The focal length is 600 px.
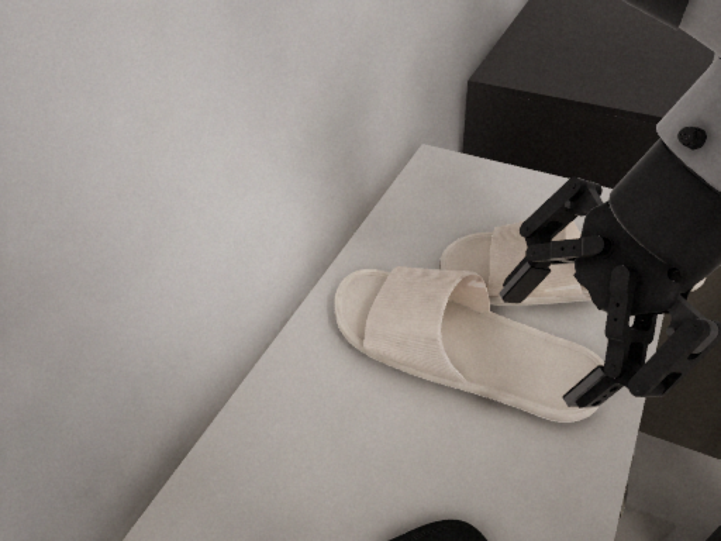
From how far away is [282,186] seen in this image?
1.706 feet

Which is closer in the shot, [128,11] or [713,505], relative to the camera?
[128,11]

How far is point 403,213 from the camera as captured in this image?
68.3cm

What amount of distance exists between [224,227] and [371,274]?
0.180 m

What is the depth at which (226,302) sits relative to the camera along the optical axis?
49.4 cm

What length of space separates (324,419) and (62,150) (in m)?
0.295

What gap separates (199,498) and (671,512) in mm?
1207

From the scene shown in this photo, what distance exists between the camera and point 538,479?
18.00 inches

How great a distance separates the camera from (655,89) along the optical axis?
0.843m

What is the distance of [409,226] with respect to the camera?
0.668m

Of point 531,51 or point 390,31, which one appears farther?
point 531,51

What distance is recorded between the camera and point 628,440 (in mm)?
476

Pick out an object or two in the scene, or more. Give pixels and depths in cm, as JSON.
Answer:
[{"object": "white slipper", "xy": [473, 350], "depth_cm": 53.3}]

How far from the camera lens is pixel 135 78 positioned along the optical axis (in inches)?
13.49

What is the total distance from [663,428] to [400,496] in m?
0.973

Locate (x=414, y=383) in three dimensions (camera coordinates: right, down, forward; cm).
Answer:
(4.7, 9.9, 52.3)

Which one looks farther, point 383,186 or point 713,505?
point 713,505

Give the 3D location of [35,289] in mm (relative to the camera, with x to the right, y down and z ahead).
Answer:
(-175, 10, 324)
